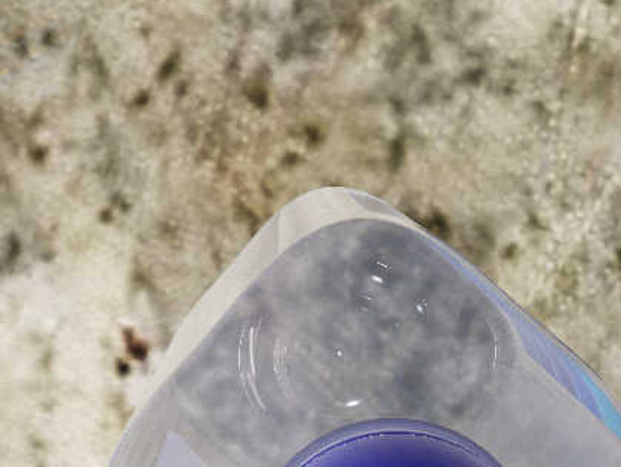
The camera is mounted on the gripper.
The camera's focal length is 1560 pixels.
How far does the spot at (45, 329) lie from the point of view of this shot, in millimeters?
329 millimeters

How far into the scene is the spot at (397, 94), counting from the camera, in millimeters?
327 millimeters

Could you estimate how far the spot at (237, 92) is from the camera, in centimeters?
32.6 centimeters

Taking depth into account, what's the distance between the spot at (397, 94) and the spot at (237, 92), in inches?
1.3 inches

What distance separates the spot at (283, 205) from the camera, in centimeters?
32.8 centimeters

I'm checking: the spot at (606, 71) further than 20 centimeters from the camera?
Yes

